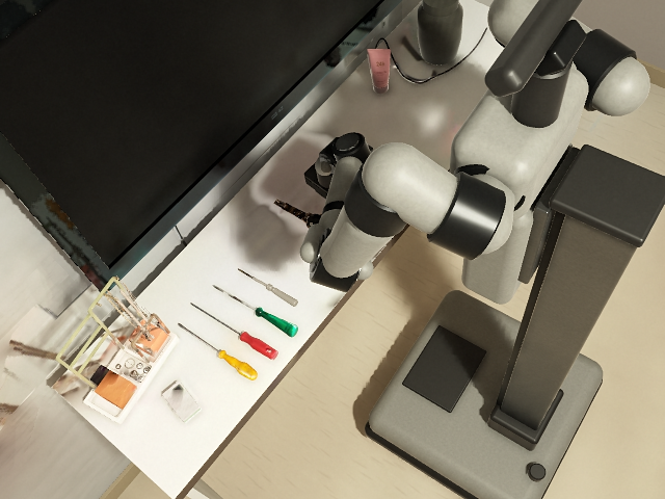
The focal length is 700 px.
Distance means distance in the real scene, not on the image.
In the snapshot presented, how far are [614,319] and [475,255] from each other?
1.44m

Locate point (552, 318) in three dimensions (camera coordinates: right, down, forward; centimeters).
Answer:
(37.2, 11.7, 119.1)

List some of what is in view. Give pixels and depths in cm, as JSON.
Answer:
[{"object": "red handled screwdriver", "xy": [271, 356], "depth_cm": 136.1}, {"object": "orange box", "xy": [124, 389], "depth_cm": 133.1}, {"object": "dark jar", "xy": [448, 27], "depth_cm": 158.2}, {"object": "green handled screwdriver", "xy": [290, 331], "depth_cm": 137.7}, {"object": "pink tube", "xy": [374, 55], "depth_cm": 158.7}, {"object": "white jewelry tray", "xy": [158, 360], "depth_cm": 138.6}]

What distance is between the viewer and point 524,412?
5.393ft

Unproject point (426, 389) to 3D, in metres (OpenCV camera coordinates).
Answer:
(0.249, 0.370, 1.863)

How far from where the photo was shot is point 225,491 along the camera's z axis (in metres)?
2.00

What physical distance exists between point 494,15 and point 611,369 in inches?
53.81

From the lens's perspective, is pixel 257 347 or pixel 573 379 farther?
pixel 573 379

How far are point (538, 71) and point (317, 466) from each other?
4.881ft

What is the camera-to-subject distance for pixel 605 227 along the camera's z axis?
0.90 m

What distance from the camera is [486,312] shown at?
6.419ft

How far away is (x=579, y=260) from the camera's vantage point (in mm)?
1002

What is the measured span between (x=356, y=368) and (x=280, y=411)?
26.2cm

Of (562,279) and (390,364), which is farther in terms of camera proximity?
(390,364)

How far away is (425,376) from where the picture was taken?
188.0cm

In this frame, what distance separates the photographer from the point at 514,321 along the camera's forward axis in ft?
6.36

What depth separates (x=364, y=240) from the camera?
35.83 inches

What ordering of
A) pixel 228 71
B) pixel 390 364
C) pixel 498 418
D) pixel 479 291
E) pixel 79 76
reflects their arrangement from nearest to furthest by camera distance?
pixel 79 76, pixel 479 291, pixel 228 71, pixel 498 418, pixel 390 364
